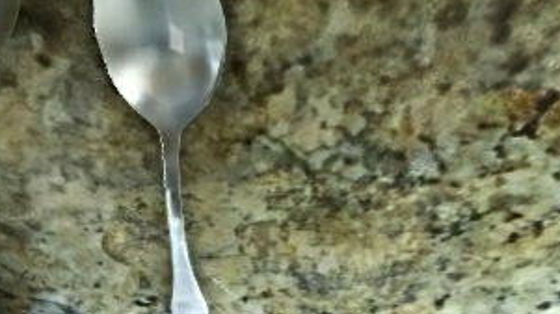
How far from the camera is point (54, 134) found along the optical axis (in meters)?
0.12

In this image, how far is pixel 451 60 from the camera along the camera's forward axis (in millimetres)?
135

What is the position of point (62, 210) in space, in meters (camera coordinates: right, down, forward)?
(-0.101, 0.023, 0.141)

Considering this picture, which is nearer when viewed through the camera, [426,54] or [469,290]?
[426,54]

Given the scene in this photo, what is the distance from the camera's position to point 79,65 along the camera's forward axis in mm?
109

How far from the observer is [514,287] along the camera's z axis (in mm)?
212

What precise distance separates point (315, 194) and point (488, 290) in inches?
4.53

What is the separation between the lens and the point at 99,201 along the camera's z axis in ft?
0.47

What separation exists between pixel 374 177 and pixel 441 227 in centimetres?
4.6

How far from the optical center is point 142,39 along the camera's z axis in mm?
105

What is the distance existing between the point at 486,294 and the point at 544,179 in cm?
7.3

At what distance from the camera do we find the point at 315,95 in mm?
133

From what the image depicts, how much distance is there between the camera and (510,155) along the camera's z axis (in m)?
0.16

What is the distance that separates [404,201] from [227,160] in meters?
0.08

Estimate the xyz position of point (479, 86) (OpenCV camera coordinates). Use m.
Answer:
(0.069, -0.029, 0.143)

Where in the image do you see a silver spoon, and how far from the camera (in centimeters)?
(173, 23), 10.4 centimeters

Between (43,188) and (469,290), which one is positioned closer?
(43,188)
